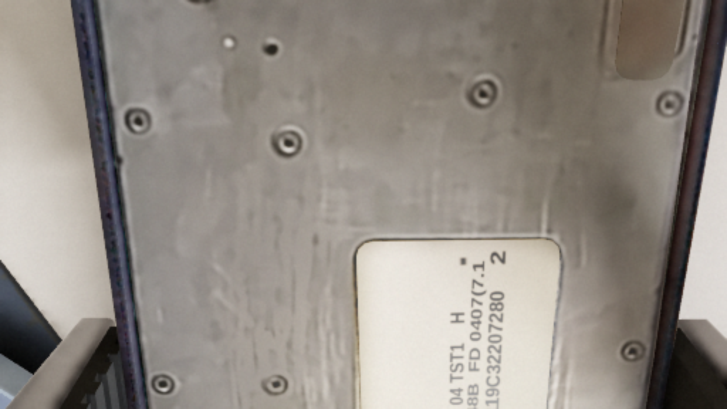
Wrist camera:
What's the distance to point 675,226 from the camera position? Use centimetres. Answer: 8.9cm.
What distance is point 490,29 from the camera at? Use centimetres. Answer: 8.0cm.
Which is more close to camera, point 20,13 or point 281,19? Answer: Point 281,19.
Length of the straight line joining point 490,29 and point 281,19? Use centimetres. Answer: 2.2cm.
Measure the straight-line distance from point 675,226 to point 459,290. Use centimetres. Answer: 2.7cm.
